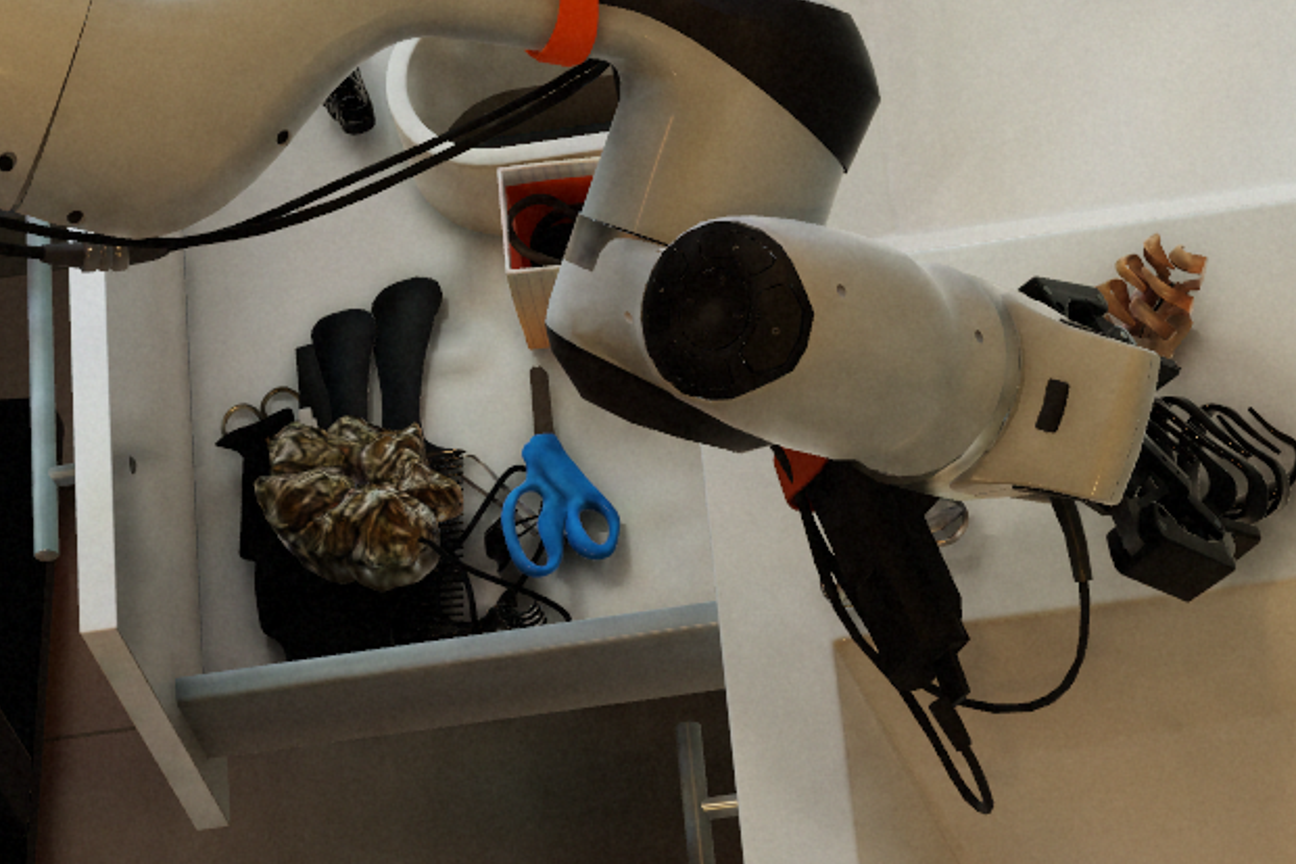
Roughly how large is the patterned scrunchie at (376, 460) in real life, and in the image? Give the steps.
Actual span ≈ 10.7 cm
Opposite edges: (254, 487), (456, 516)
Apparent span = √((456 − 254)² + (516 − 487)²) = 204 px
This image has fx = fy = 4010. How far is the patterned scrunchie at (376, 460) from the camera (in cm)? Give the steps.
Depth = focal length × actual span / apparent span = 4010 × 10.7 / 204 = 210.3 cm
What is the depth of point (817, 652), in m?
1.783
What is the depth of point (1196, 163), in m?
2.021
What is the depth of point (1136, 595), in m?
1.779
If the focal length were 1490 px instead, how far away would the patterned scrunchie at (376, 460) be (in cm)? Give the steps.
Depth = focal length × actual span / apparent span = 1490 × 10.7 / 204 = 78.2 cm
